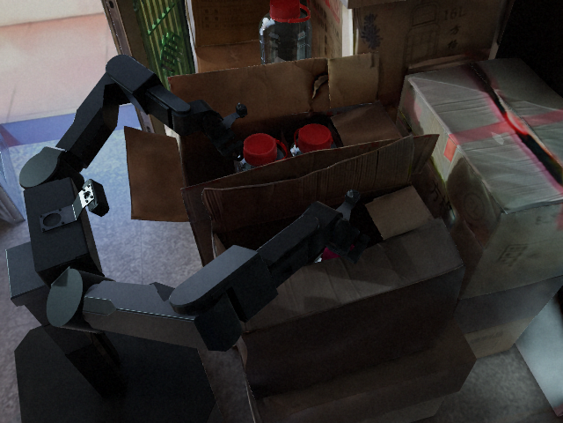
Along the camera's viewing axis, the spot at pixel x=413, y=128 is 1.5 m out.
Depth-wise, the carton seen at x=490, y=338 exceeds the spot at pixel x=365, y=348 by 0.5 m.
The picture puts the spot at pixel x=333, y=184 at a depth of 1.2 m.
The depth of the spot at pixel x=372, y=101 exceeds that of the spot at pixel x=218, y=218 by 0.4 m.
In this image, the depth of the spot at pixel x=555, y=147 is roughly 1.3 m.
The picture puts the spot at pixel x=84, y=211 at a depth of 1.2 m.
